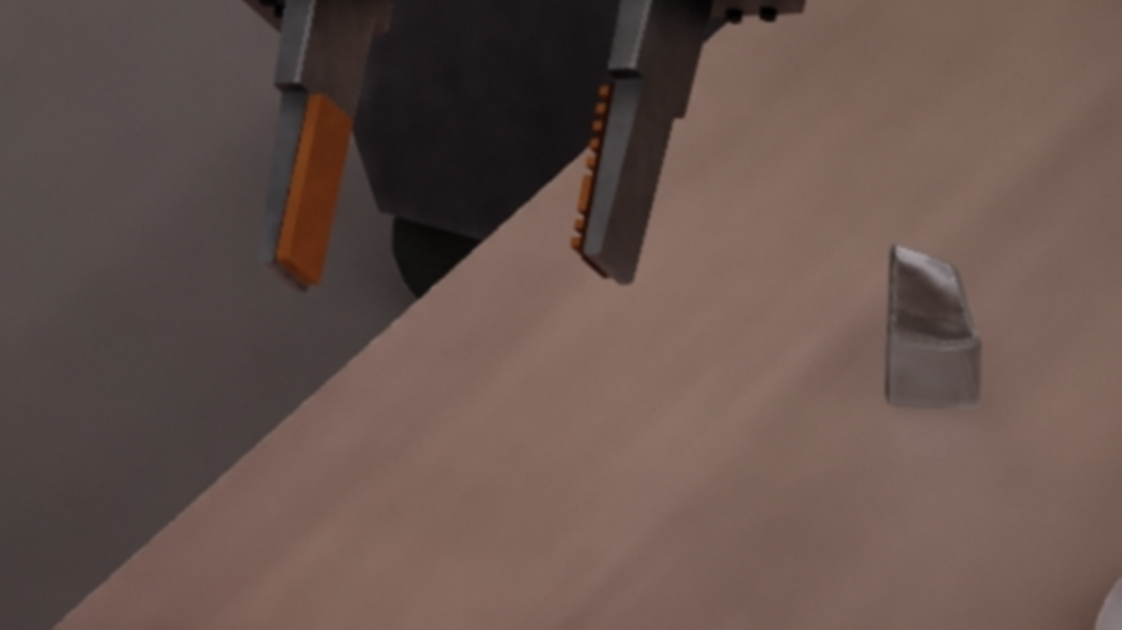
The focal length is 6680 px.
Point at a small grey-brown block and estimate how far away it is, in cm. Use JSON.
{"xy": [929, 369], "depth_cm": 174.1}
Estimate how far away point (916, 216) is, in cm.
182.0
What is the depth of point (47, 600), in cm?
288.2
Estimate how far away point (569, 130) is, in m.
2.872
